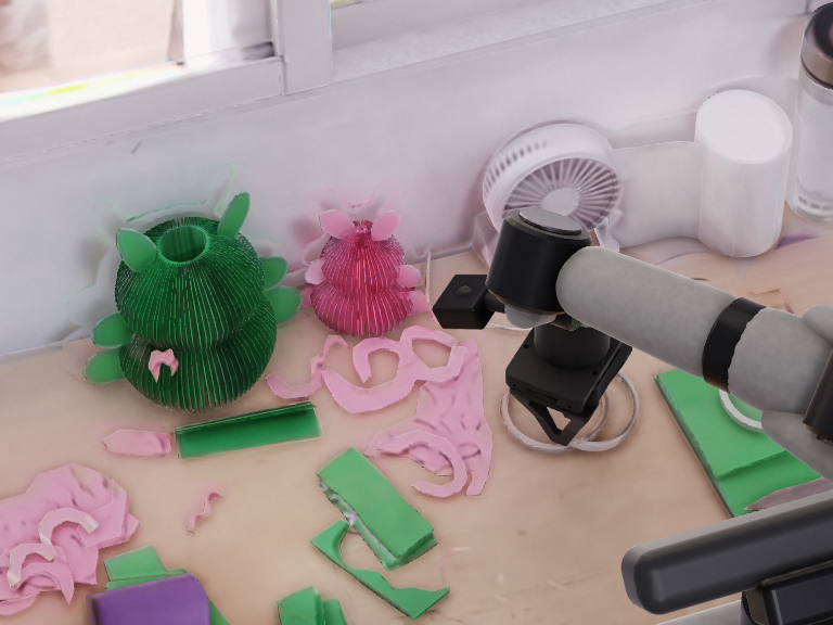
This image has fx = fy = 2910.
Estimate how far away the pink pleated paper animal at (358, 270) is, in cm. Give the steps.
Physical span ~ 9.3 cm
Opposite edges: (300, 292), (404, 254)
Span in pixels = sqrt((404 - 300)**2 + (292 - 254)**2) = 111 px
Distance from the camera = focal length * physical span / span in pixels = 2910 * 9.3 / 111 = 243.8 cm
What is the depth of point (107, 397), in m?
2.313
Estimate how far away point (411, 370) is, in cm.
233.0
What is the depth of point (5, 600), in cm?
218.9
